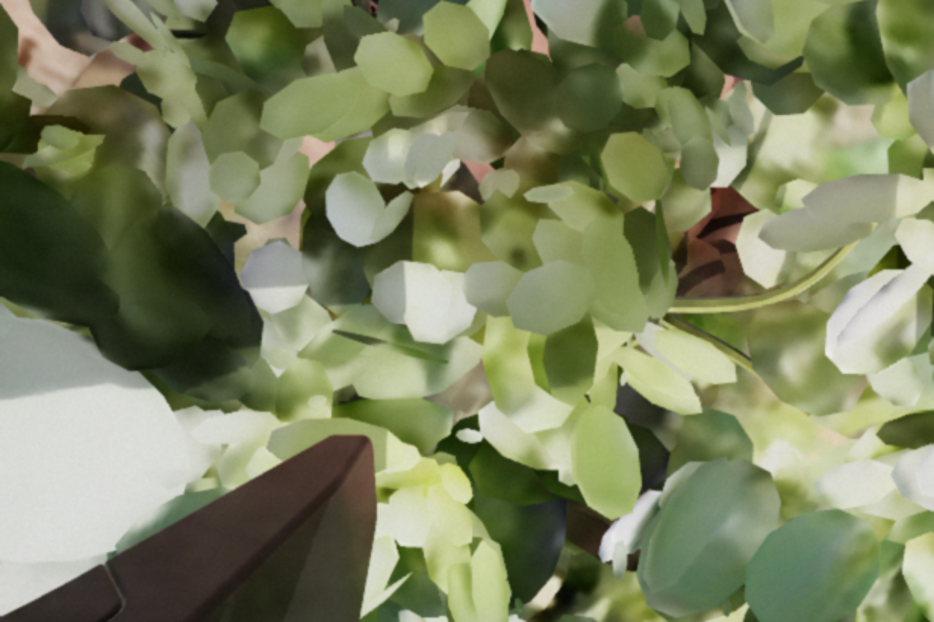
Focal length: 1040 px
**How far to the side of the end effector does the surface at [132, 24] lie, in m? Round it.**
About 0.06 metres left.

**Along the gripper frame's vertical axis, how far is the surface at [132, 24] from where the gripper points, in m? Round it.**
For the arm to point straight at the surface at [132, 24], its up/down shift in the end effector's frame is 0.04 metres up.

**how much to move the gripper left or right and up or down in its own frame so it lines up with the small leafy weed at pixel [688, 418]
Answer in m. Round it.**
The gripper should go 0.01 metres right and 0.03 metres down.

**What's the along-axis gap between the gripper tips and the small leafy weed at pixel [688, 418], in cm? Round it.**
About 7 centimetres.

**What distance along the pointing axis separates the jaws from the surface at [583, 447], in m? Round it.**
0.01 metres.

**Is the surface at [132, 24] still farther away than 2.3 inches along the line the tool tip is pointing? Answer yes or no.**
no

